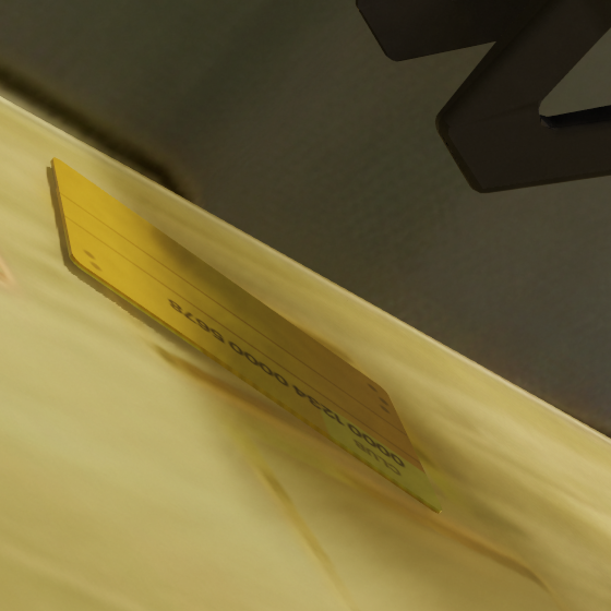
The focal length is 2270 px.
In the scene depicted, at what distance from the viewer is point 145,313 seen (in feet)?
1.29

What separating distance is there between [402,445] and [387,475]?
0.085 ft

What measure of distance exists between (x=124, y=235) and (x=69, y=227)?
0.02m

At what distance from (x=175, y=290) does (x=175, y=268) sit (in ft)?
0.05

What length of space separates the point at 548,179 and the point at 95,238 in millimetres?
93

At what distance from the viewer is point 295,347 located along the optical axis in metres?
0.45

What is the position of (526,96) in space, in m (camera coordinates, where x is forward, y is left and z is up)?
(0.349, -0.034, 0.032)

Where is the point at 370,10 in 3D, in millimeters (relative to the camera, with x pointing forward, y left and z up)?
(415, -12, 54)

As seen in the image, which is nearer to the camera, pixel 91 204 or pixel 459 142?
pixel 459 142

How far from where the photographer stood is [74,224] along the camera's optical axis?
1.336ft

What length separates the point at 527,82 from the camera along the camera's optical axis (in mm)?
348

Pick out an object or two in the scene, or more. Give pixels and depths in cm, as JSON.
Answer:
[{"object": "yellow credit card", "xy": [126, 238], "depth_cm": 42.4}]

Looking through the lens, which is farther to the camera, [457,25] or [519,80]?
[457,25]

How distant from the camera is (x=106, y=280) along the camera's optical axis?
0.39 meters

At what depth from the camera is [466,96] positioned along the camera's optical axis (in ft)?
1.15

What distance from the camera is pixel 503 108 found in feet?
1.15

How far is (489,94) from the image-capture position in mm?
349

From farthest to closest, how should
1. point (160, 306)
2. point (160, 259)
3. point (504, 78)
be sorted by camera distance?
point (160, 259) > point (160, 306) > point (504, 78)
